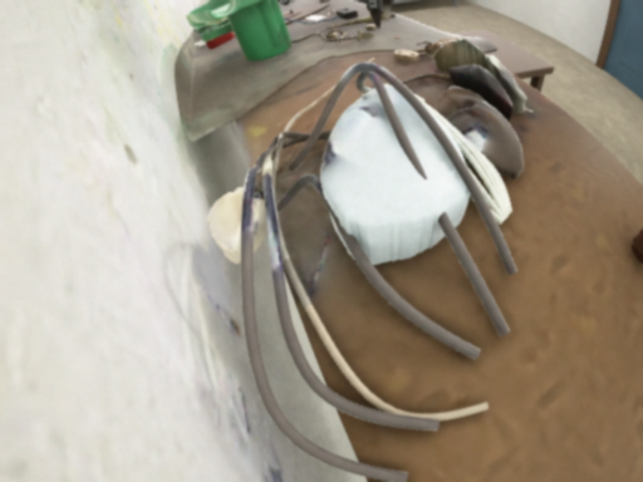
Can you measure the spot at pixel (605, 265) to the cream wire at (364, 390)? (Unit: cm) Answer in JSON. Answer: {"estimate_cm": 21.9}
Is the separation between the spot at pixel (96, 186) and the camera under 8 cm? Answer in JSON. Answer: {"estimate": false}
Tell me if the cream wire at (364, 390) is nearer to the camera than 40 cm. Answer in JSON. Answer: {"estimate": true}
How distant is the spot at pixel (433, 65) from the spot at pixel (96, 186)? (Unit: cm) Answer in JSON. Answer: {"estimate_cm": 42.3}
